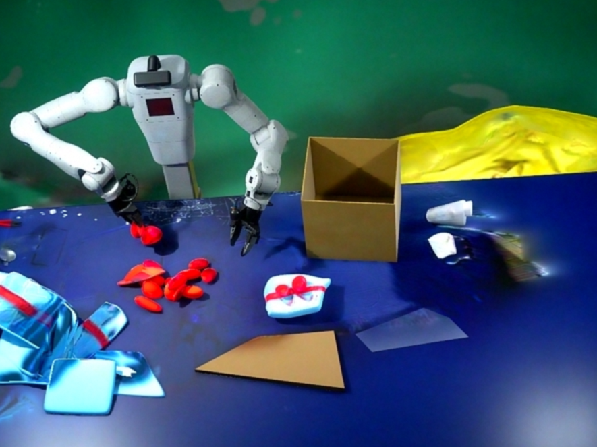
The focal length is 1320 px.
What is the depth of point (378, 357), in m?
4.334
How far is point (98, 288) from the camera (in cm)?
458.9
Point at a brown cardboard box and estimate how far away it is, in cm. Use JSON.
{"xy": [337, 220], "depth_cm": 445.9}
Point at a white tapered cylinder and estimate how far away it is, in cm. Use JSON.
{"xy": [457, 215], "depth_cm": 463.3}
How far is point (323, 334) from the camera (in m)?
4.392
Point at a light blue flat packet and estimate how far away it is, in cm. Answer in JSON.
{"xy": [85, 394], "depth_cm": 426.6}
